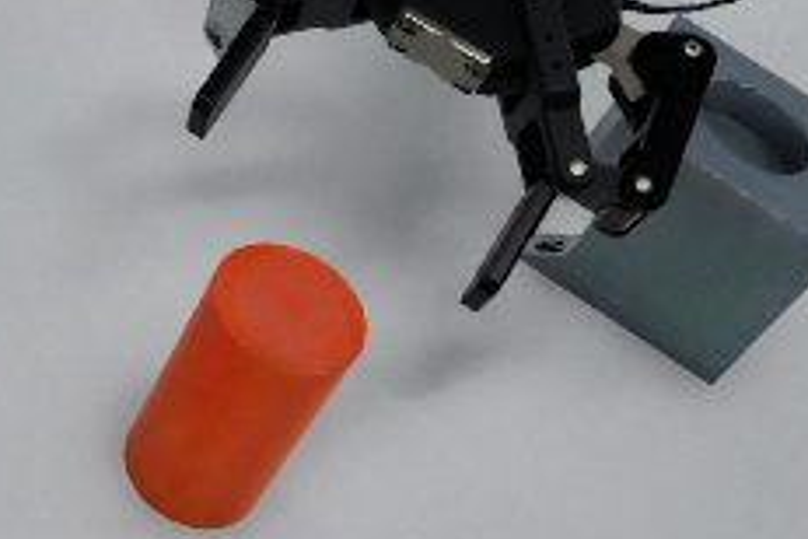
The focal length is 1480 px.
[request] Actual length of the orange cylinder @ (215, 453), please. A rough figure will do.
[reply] about 4 in
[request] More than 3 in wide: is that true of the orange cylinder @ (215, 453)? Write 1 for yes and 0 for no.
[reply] 0
